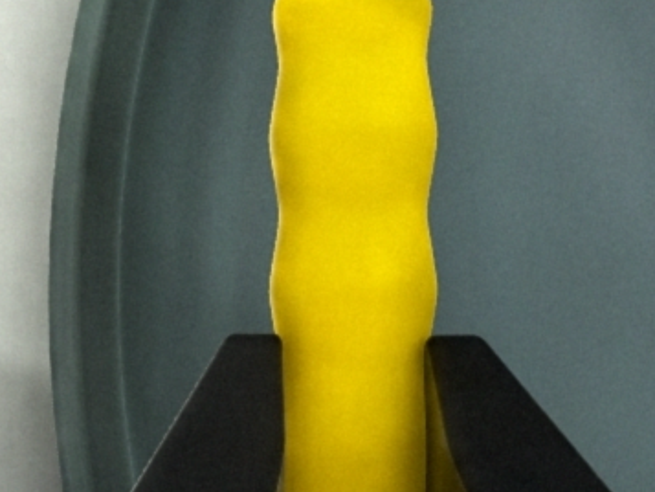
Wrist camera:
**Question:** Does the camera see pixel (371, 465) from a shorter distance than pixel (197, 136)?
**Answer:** Yes

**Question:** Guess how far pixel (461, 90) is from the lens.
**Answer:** 0.190 m

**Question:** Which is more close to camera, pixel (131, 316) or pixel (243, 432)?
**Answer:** Pixel (243, 432)

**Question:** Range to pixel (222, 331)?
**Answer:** 0.181 m

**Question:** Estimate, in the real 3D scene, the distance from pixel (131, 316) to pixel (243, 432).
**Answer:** 0.064 m

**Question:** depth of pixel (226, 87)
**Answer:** 0.180 m

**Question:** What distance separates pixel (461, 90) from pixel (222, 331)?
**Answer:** 0.039 m

